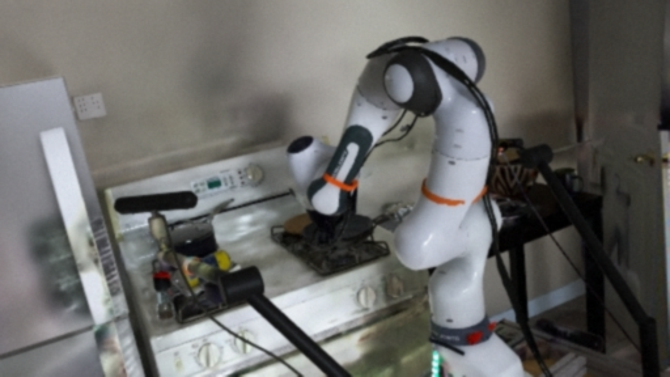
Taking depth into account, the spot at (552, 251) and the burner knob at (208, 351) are 2.12 m apart.
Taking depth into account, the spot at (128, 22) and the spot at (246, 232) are 0.79 m apart.
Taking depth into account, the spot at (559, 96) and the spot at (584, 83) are 0.15 m apart.
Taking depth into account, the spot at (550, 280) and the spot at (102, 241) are 2.42 m apart.
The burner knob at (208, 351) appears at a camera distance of 1.41 m.
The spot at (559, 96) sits 2.84 m from the camera.
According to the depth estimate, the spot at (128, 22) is 1.96 m from the camera.
